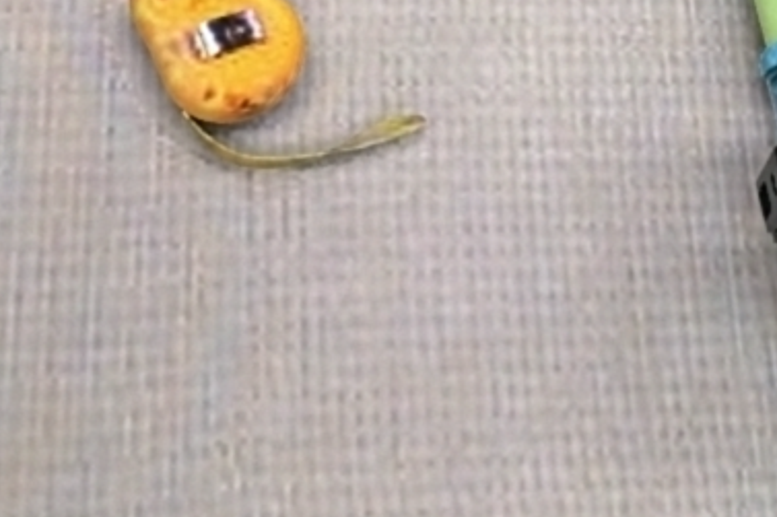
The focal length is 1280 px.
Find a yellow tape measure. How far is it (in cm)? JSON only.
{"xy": [227, 42], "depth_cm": 63.5}
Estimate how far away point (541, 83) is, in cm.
68.4
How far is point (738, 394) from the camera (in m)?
0.640
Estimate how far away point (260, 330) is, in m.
0.631
